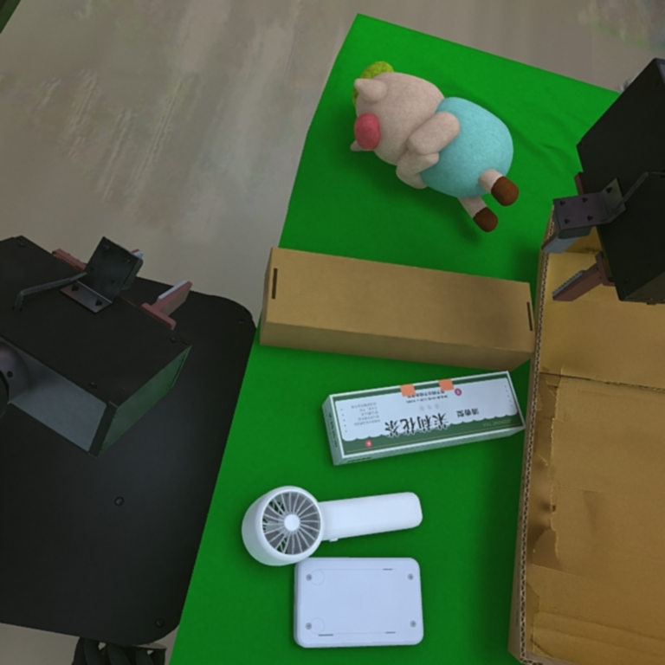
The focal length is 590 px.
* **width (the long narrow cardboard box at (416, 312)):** 9 centimeters
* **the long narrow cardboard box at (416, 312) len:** 27 centimeters
